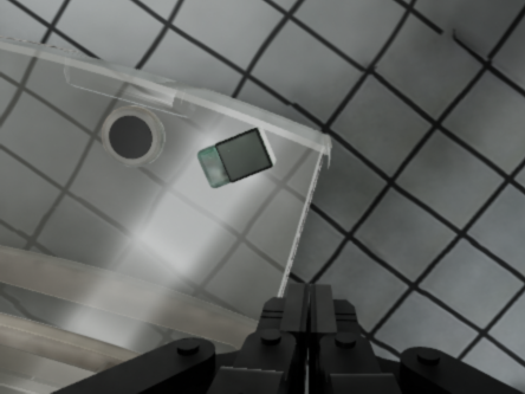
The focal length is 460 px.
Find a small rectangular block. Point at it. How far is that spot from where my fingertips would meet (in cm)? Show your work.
Where the fingertips would meet: at (308, 321), depth ≈ 14.7 cm
Small rectangular block: at (212, 159), depth ≈ 21.4 cm
Forward = object depth - fingertip depth = 21.4 - 14.7 = 6.7 cm
Right of the fingertips ≈ -4.4 cm
Down from the fingertips ≈ -5.2 cm
Distance = √(forward² + right² + down²) = √(6.7² + (-4.4)² + (-5.2)²) = 9.6 cm
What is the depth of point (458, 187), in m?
0.248
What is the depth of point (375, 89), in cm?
24.0
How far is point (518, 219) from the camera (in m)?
0.250
